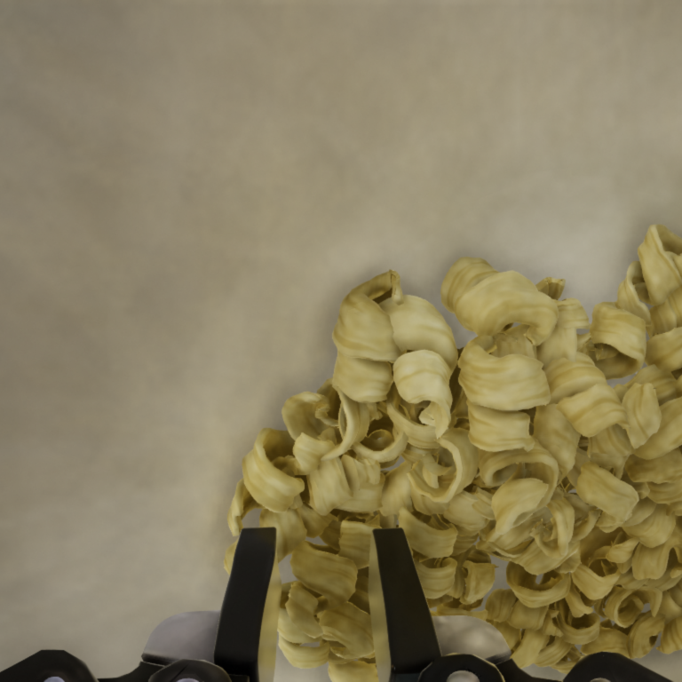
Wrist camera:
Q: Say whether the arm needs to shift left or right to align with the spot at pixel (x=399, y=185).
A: Right.
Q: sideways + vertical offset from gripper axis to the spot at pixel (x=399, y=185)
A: 1.5 centimeters right, 8.1 centimeters up.
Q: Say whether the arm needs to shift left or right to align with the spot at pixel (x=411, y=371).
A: Right.
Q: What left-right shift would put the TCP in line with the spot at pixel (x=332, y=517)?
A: 0.2 centimeters right.
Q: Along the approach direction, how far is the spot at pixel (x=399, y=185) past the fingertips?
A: 0.9 centimeters.
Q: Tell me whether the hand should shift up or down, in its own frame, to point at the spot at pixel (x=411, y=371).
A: Up.
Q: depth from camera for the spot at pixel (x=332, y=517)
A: 9.9 centimeters.
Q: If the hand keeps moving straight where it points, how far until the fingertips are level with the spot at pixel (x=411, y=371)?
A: 0.9 centimeters.
